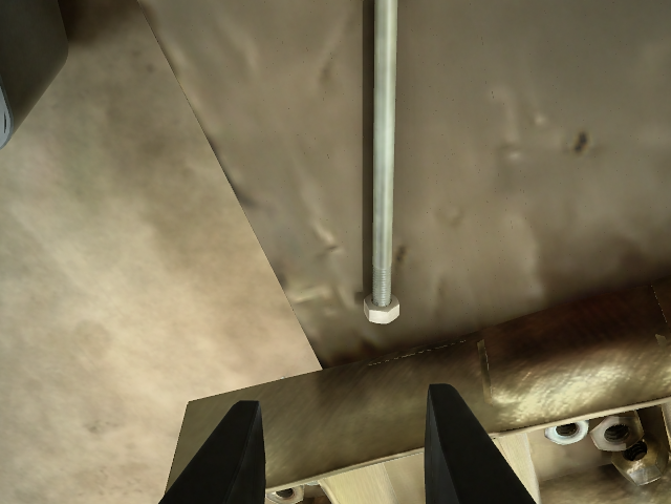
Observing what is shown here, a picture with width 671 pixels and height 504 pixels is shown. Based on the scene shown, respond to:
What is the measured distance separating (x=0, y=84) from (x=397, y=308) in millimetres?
718

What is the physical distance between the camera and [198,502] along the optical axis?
0.280 feet

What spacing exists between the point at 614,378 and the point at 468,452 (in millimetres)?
127

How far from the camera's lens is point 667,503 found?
243mm

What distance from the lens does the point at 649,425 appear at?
24.9cm

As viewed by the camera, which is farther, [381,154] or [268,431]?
[268,431]

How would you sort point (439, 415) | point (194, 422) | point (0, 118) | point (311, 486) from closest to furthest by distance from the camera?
point (439, 415) < point (194, 422) < point (311, 486) < point (0, 118)

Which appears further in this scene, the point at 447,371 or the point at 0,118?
the point at 0,118

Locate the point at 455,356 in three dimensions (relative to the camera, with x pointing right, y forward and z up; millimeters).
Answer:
(32, 230, -28)

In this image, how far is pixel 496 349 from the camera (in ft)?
0.741

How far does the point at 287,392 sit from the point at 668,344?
101 mm

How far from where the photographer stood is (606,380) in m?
0.204

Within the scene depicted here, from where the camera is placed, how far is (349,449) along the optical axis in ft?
0.704

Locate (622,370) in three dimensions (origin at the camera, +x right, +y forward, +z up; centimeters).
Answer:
(6.9, 20.5, -2.8)

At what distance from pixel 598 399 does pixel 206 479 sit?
0.134m

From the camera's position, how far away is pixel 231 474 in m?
0.091

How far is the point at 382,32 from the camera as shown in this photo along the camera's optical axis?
180 millimetres
